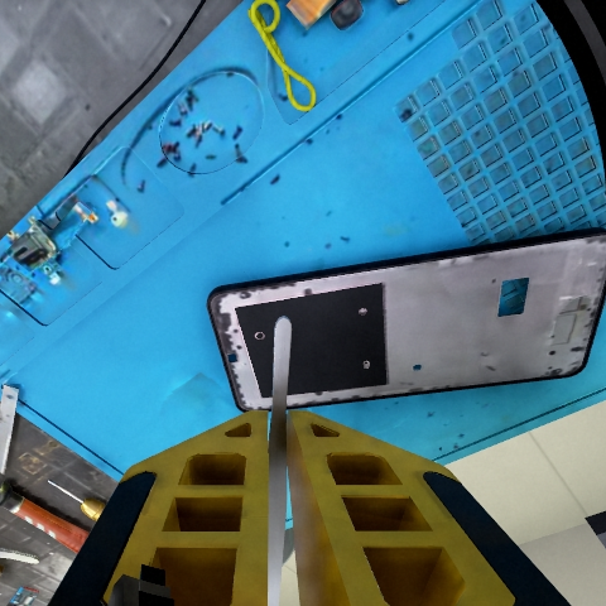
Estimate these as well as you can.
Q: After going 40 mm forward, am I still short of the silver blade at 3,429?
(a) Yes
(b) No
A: a
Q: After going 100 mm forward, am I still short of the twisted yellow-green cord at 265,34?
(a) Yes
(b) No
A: b
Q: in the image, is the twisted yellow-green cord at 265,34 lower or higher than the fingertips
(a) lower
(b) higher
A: b
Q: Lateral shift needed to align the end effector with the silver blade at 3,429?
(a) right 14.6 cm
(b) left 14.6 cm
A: b
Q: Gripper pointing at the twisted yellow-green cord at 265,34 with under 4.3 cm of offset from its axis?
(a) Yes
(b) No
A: b
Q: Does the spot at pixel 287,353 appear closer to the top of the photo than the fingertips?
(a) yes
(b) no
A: a
